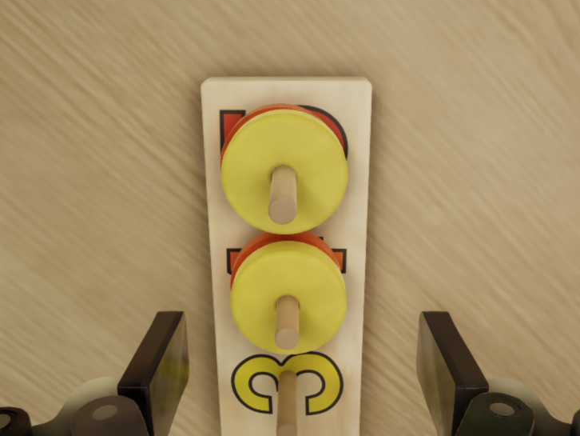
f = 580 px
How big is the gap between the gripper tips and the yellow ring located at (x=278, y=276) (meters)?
0.018 m.
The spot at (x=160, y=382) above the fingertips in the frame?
No.
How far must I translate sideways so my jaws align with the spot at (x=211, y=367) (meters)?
About 0.037 m left, I think.
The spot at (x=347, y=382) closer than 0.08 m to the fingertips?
yes
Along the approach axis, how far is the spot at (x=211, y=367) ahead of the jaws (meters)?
0.048 m from the fingertips.
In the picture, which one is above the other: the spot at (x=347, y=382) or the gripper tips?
In the picture, the gripper tips are above the spot at (x=347, y=382).
